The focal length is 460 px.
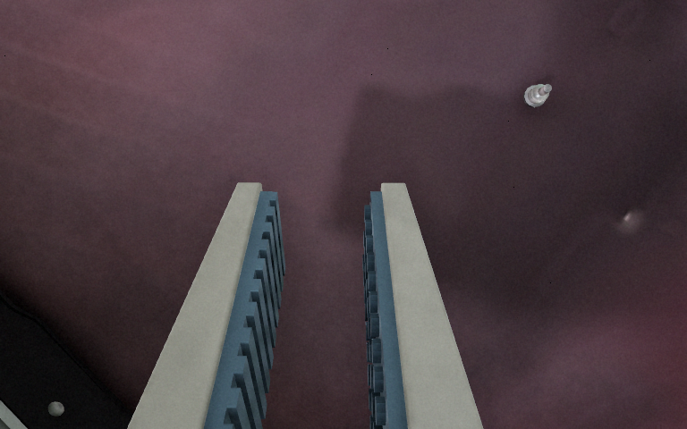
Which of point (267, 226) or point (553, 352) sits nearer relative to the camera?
point (267, 226)

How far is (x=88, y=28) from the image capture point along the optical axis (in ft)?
0.430

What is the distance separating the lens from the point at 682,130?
0.131m

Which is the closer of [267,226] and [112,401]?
[267,226]

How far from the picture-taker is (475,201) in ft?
0.429

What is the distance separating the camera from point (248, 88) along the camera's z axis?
0.131 meters

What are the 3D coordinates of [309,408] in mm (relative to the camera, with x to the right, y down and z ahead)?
(-9, 55, 130)

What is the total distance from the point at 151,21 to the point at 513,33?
0.338ft

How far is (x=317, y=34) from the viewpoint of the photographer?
131 mm

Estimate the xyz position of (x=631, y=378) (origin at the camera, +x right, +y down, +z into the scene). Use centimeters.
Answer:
(8.1, 4.6, 13.0)

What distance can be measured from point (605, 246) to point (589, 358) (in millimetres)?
32

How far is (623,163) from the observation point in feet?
0.430

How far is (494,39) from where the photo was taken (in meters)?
0.131

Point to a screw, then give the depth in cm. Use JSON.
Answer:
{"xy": [541, 91], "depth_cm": 12.3}

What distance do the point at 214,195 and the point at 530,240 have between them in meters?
0.091

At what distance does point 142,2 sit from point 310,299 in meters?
0.097

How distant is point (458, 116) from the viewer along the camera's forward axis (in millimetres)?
131
